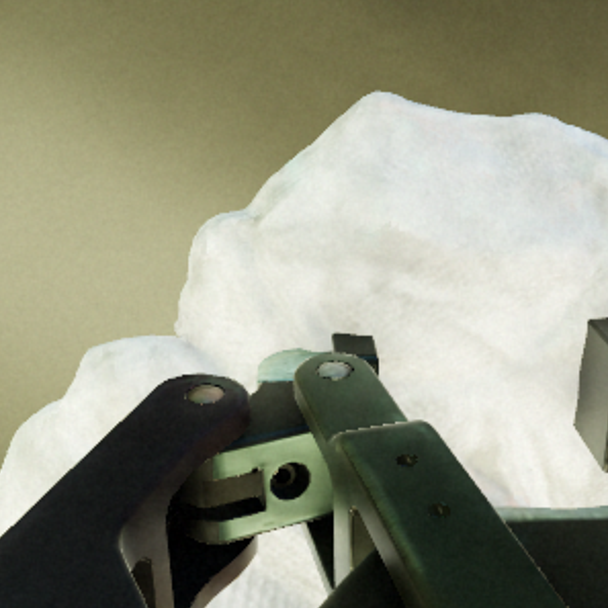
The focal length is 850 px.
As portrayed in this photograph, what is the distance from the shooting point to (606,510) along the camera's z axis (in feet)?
0.326

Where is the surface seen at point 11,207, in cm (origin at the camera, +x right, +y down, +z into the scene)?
(-11.3, -3.7, 32.4)

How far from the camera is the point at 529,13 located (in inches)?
11.29

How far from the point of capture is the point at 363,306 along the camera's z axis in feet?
0.450

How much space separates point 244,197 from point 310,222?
7.51 inches

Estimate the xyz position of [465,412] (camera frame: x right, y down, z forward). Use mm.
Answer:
(27, 18, 147)

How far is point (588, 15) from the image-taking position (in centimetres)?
28.8

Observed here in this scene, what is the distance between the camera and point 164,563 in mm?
105

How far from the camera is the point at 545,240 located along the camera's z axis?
0.450 feet

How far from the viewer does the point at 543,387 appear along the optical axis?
0.485 feet

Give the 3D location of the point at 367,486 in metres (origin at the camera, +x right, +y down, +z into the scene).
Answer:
(0.007, 0.019, 0.092)

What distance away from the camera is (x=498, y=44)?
293 millimetres

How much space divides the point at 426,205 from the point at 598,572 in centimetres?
6.3

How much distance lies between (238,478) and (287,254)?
3.7 centimetres

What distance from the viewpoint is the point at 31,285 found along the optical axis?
34.4 centimetres
